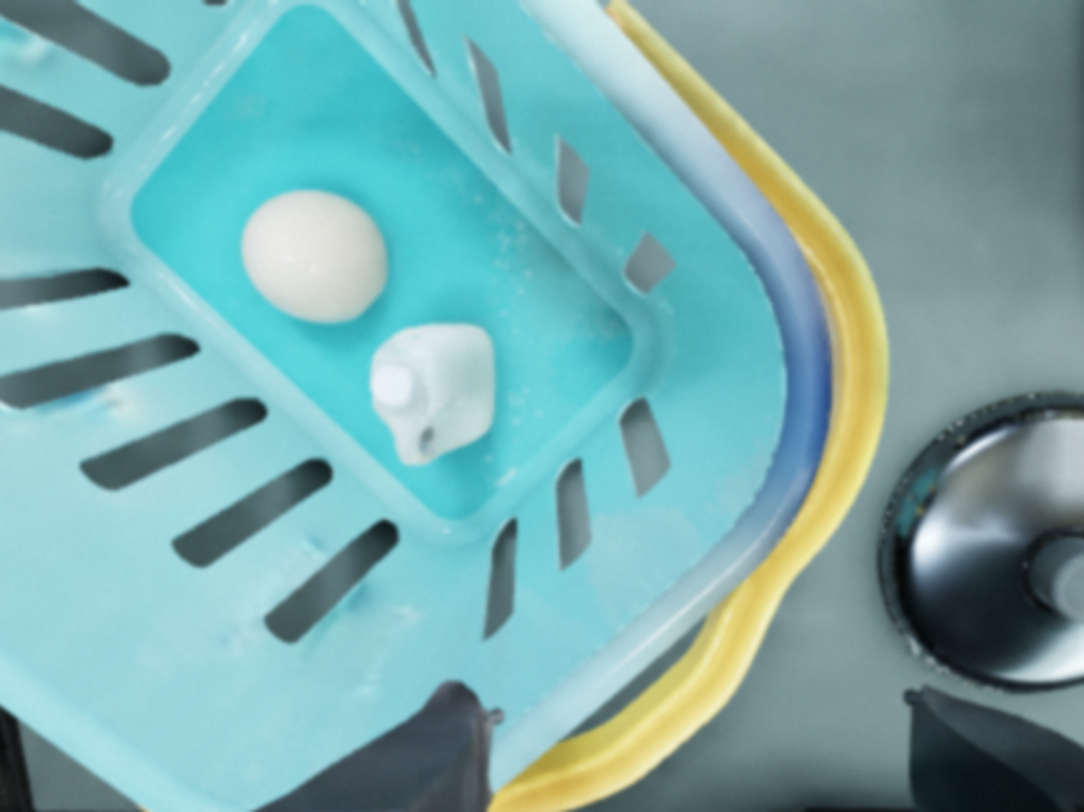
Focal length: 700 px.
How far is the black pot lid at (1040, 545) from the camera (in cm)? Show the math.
Real size ≈ 11.4 cm
Endpoints: (1040, 392), (1040, 692)
Size in pixels = 692 − 392 = 300 px
Distance = focal length × real size / size in pixels = 700 × 11.4 / 300 = 26.6 cm
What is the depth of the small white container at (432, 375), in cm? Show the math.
Real size ≈ 4.2 cm
Endpoints: (432, 324), (432, 462)
Size in pixels = 462 − 324 = 138 px
Distance = focal length × real size / size in pixels = 700 × 4.2 / 138 = 21.3 cm
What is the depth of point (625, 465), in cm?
20.7
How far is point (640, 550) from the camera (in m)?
0.16
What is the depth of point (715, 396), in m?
0.18
